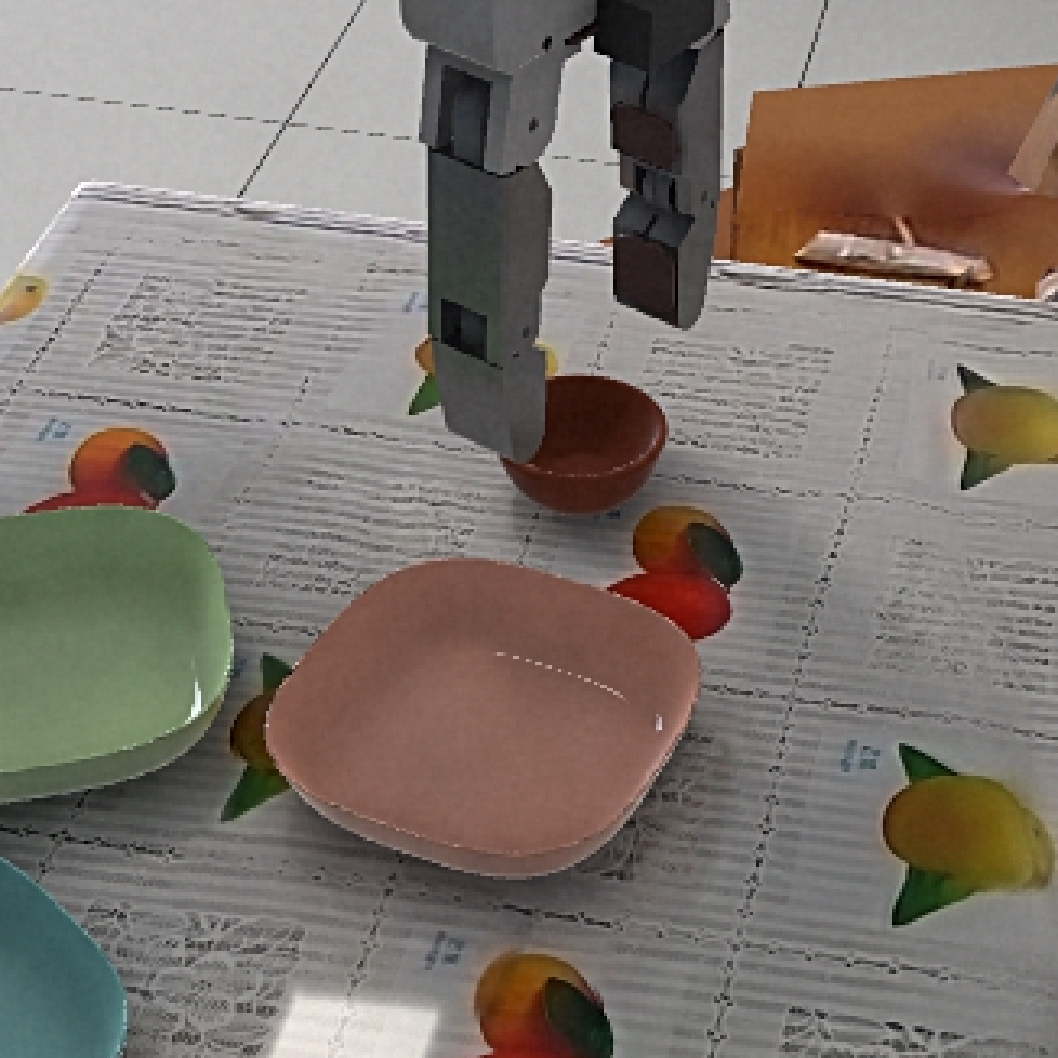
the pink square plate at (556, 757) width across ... 14 cm
